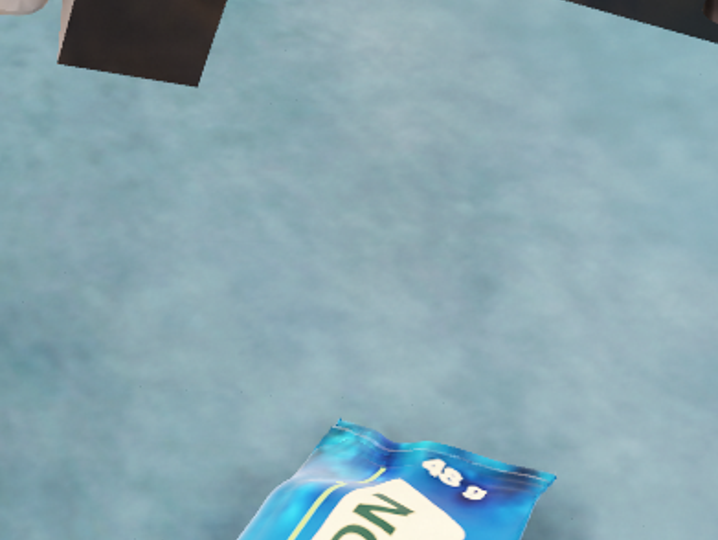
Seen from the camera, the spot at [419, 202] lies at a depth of 575 mm.
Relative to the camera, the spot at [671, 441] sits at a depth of 524 mm.
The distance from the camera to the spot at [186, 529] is 522 mm.
